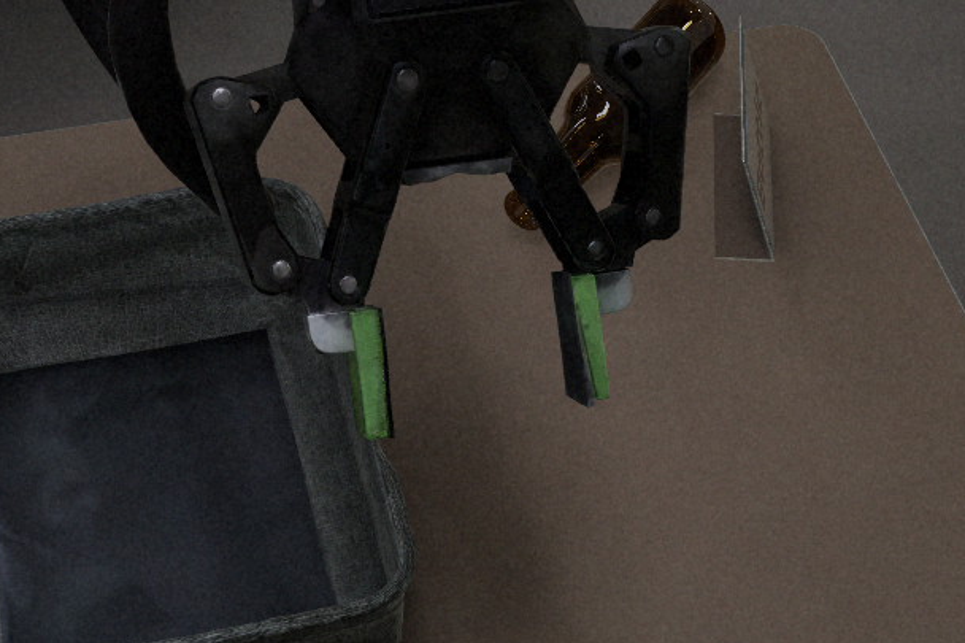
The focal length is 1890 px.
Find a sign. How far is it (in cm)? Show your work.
Pixel: (751, 234)
Opposite edges: (741, 16), (744, 260)
Size in the image = √((744 - 741)² + (260 - 16)²) = 244 px
Real size ≈ 14.2 cm
Distance from the camera = focal length × real size / size in the image = 1890 × 14.2 / 244 = 110.0 cm
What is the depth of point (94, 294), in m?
1.03
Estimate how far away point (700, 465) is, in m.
0.98
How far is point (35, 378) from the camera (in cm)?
100.3
